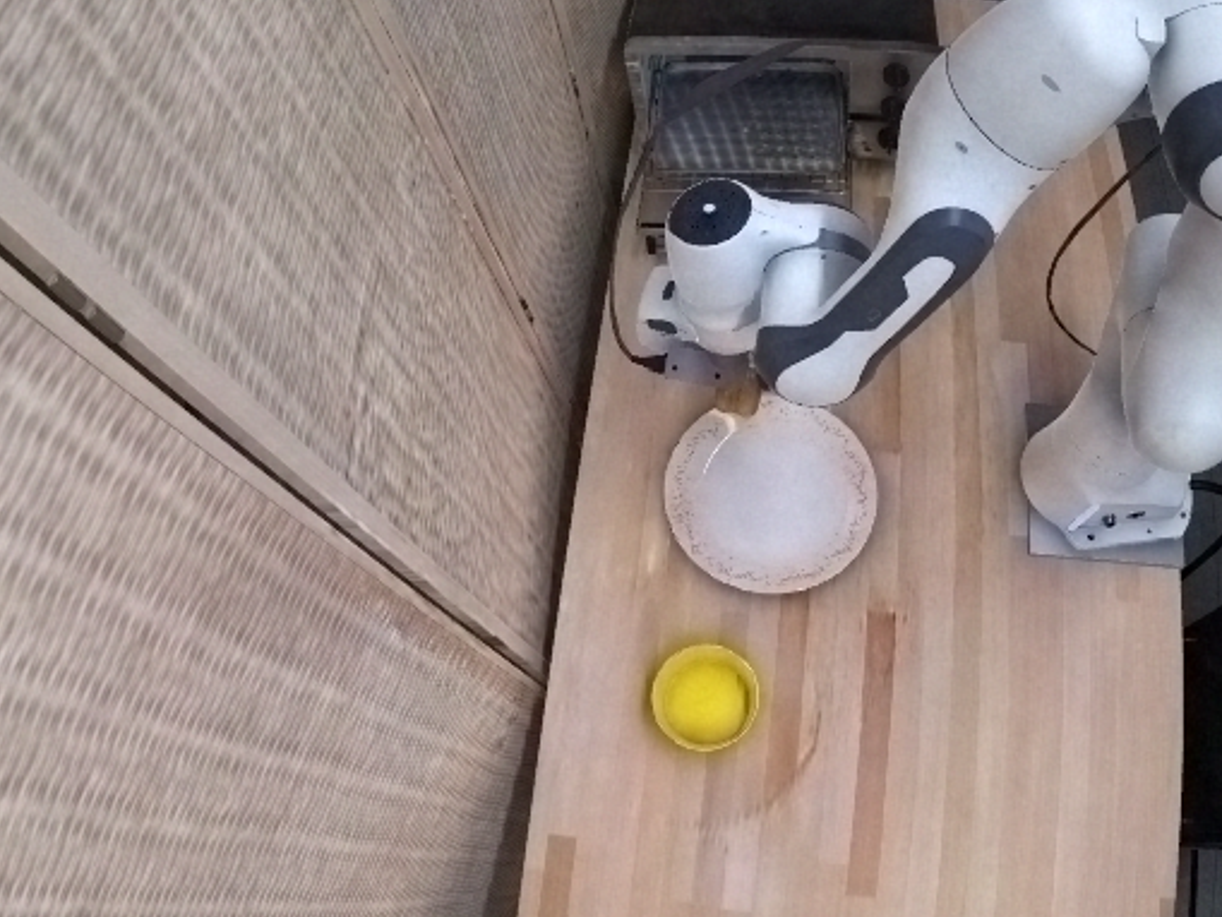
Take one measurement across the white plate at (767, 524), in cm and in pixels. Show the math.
Actual size ≈ 25.2 cm
Edge pixels: (665, 493), (876, 493)
Size in pixels = 876 - 665 = 211 px
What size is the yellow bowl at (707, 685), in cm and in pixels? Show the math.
Actual size ≈ 11.8 cm
Edge pixels: (667, 735), (742, 660)
Size in pixels = √((742 - 667)² + (735 - 660)²) = 106 px
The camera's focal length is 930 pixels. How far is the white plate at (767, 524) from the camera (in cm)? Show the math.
Depth = focal length · actual size / size in pixels = 930 · 25.2 / 211 = 111.1 cm
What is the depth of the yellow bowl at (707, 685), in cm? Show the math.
Depth = focal length · actual size / size in pixels = 930 · 11.8 / 106 = 103.5 cm
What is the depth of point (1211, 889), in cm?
155.0
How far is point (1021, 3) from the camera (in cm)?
44.7
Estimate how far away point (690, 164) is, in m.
1.147
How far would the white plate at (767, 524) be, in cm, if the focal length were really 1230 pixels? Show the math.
Depth = focal length · actual size / size in pixels = 1230 · 25.2 / 211 = 146.9 cm
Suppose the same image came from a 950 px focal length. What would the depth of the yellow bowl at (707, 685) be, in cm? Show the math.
Depth = focal length · actual size / size in pixels = 950 · 11.8 / 106 = 105.8 cm
